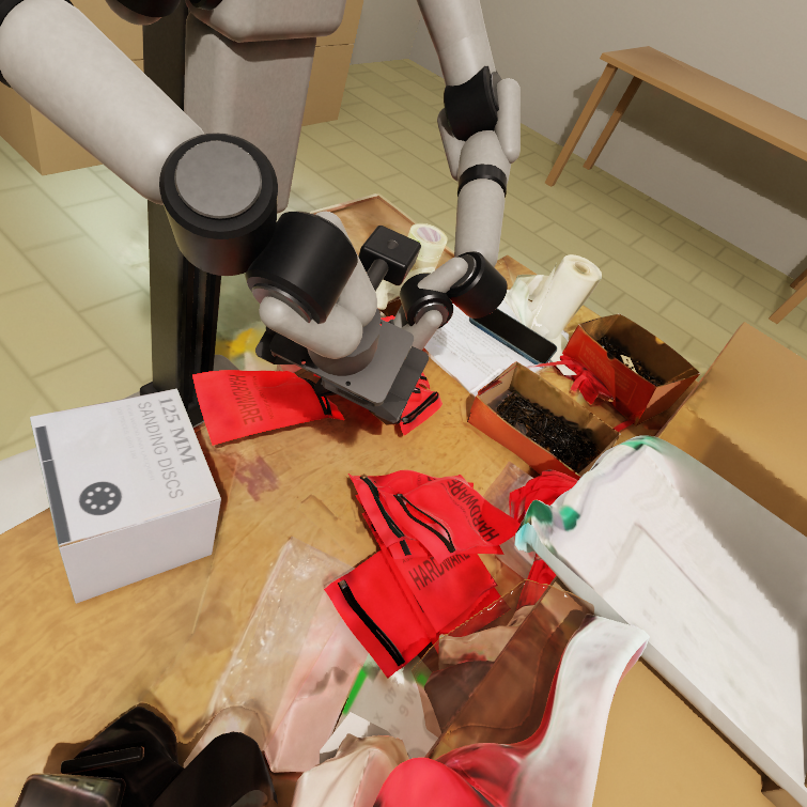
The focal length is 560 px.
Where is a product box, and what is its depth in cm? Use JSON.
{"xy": [91, 463], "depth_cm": 56.1}
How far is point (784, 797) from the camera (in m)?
0.466
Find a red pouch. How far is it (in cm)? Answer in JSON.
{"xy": [245, 399], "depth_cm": 75.5}
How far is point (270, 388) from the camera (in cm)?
78.2
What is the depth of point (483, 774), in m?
0.392
